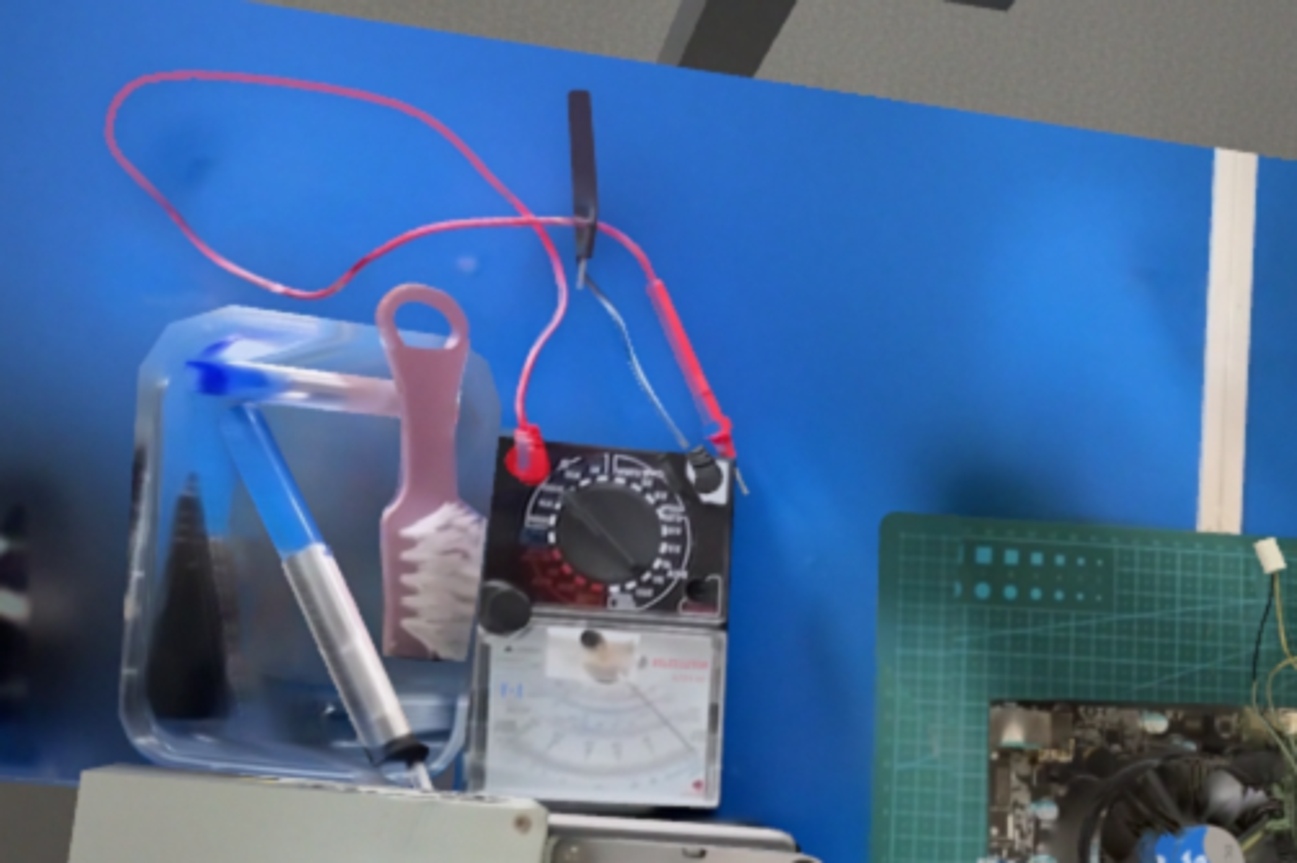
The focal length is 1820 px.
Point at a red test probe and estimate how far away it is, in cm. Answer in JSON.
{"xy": [691, 368], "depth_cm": 76.9}
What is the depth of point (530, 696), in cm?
72.3
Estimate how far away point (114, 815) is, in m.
0.582
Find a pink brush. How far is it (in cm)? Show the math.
Location: (417, 618)
Edge pixels: (427, 286), (435, 661)
Span in pixels = √((435 − 427)² + (661 − 286)²) = 375 px
Actual span ≈ 14.8 cm
Distance from the camera = focal length × actual span / span in pixels = 1820 × 14.8 / 375 = 71.8 cm
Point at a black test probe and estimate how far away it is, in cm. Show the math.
Location: (582, 197)
Edge pixels: (579, 90), (588, 258)
Span in pixels = √((588 − 579)² + (258 − 90)²) = 168 px
Actual span ≈ 7.3 cm
Distance from the camera = focal length × actual span / span in pixels = 1820 × 7.3 / 168 = 79.1 cm
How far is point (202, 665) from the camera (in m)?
0.722
